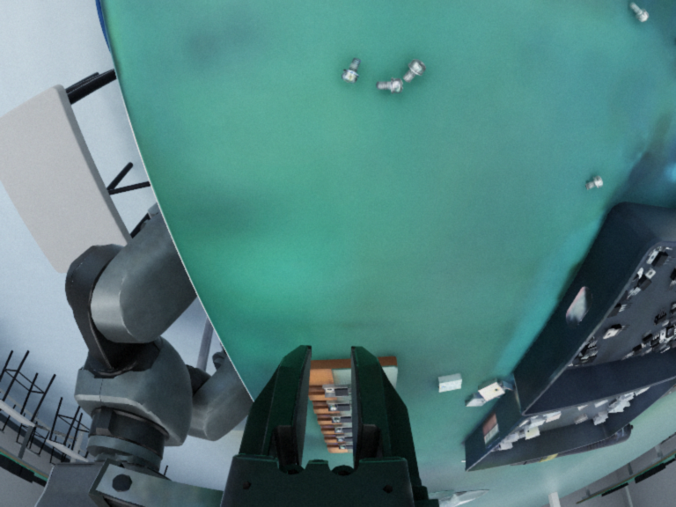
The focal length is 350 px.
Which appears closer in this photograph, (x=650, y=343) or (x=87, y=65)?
(x=650, y=343)

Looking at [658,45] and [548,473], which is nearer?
[658,45]

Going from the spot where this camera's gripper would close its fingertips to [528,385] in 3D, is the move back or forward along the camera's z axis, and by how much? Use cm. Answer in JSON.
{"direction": "forward", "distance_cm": 6.5}

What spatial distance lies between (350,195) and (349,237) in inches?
0.82

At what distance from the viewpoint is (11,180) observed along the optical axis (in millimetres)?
426

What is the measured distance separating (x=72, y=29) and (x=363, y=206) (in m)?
1.035

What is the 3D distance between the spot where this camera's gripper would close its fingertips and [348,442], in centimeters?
21.4

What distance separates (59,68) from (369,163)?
1085 mm

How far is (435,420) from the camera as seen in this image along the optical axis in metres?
0.291

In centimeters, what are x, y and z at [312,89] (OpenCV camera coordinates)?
(-0.9, -5.5, 11.0)

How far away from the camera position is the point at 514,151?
123 mm

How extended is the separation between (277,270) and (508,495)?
104.1cm

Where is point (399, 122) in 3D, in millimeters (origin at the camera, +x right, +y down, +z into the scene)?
(22, -46, 118)

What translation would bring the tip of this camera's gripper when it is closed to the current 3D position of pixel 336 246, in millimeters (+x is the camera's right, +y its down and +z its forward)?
(3, -42, 12)

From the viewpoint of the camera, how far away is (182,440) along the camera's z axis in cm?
34.8

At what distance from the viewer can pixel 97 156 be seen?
2.857ft

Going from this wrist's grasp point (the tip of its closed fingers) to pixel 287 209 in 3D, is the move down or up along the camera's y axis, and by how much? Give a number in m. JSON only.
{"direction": "up", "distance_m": 0.057}

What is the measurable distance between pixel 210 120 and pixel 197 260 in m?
0.072

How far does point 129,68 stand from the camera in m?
0.099

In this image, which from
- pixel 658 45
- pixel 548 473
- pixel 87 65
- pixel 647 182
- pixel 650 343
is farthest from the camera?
pixel 87 65

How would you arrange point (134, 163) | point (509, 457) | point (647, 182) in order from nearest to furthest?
1. point (647, 182)
2. point (509, 457)
3. point (134, 163)

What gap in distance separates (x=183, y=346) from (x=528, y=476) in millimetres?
1471

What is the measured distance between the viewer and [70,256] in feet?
1.788

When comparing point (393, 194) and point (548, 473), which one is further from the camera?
point (548, 473)

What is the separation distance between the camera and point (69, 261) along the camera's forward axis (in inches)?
21.82

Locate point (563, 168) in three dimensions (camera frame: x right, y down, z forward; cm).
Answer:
(9.7, -3.6, 12.6)

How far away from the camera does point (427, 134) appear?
12.0cm
